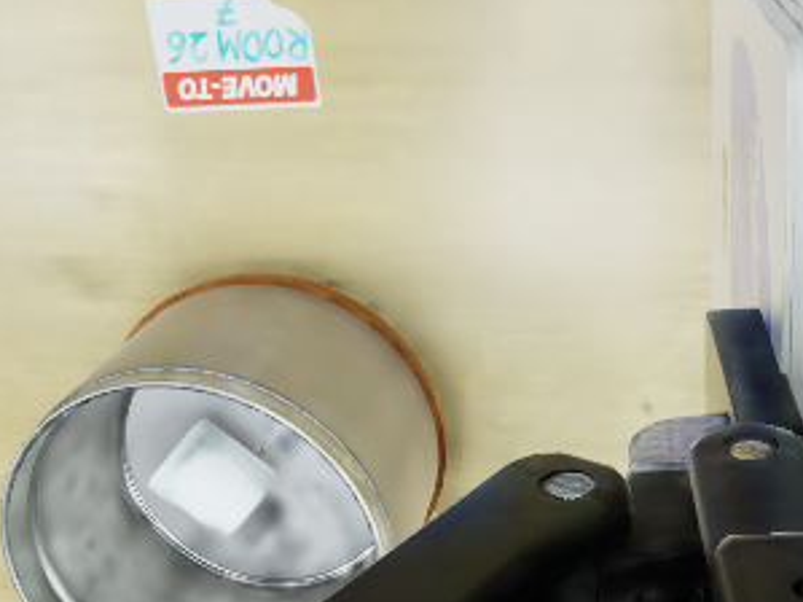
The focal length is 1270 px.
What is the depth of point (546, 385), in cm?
42.3
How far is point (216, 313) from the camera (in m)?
0.382
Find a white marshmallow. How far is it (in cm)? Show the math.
Position in the image: (229, 471)
Edge pixels: (174, 451), (253, 510)
Size in pixels = √((253 − 174)² + (510 − 451)²) = 99 px
Physical size ≈ 3.0 cm
Depth = focal length × physical size / size in pixels = 1270 × 3.0 / 99 = 38.5 cm
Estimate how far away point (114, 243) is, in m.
0.422
